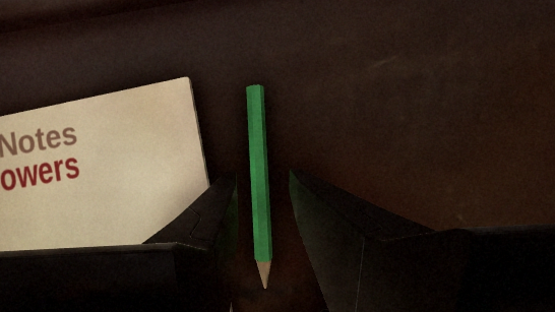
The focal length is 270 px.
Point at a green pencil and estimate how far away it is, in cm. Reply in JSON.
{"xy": [254, 99], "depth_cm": 11.8}
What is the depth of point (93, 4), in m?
0.120
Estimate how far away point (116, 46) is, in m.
0.126
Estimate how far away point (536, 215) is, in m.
0.126
